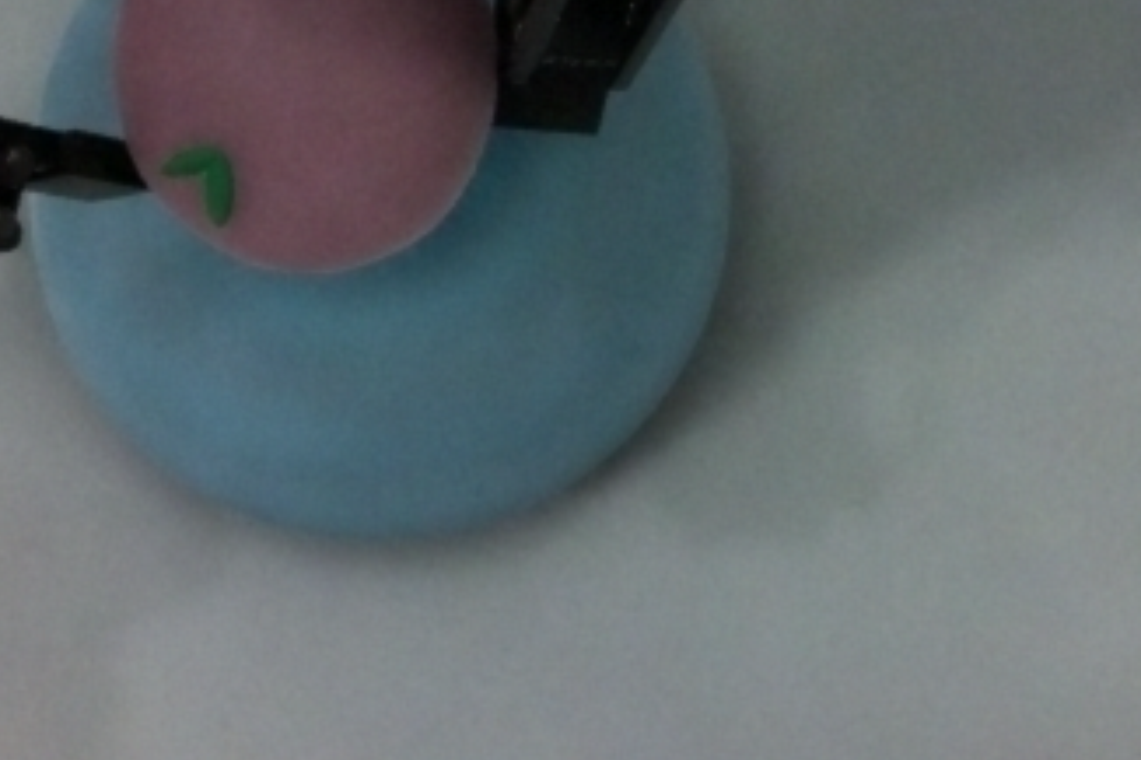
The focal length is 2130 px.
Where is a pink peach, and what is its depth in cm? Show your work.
Position in the image: (320, 71)
Edge pixels: (112, 70), (493, 70)
Size in pixels = 493 - 112 = 381 px
Real size: about 6.0 cm
Depth = focal length * real size / size in pixels = 2130 * 6.0 / 381 = 33.5 cm
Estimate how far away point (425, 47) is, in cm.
32.4
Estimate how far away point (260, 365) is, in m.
0.389
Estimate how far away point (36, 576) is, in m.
0.443
